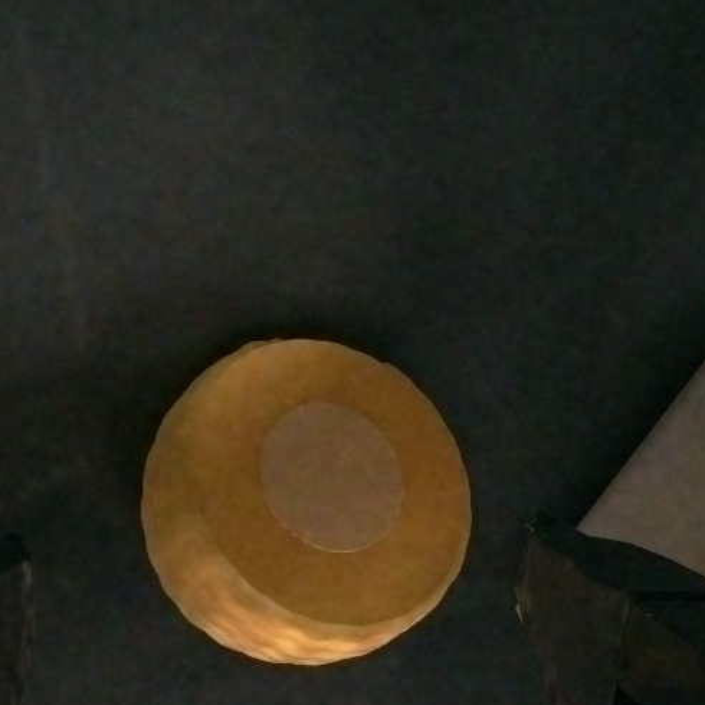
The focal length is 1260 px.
Set the gripper width for the yellow orange toy food: how wide is it, in centimetres? A rough figure will do. Write numbers in words.

Four centimetres.

